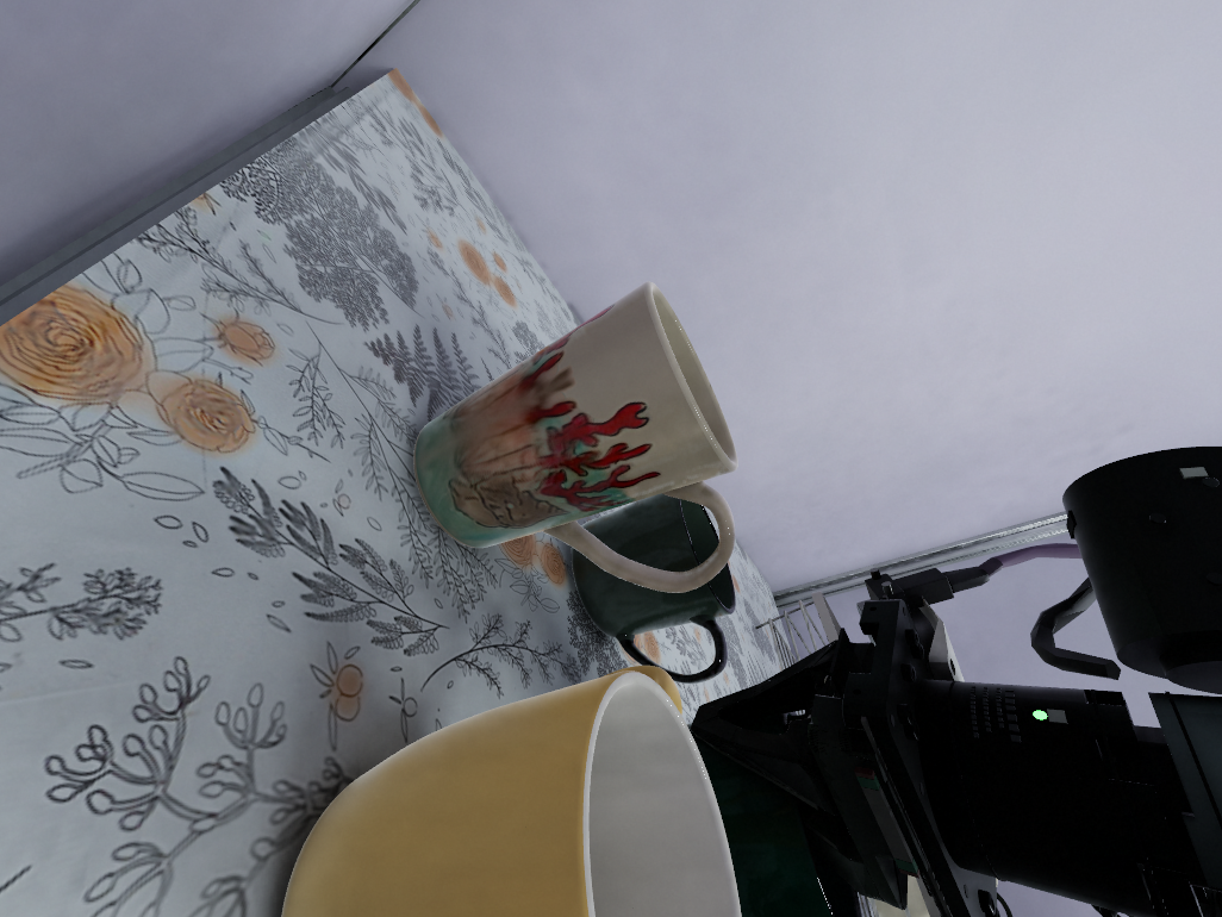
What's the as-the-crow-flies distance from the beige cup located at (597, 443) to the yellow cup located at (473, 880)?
13.5 centimetres
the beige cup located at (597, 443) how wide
13.0 centimetres
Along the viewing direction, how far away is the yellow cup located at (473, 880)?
9.7 centimetres
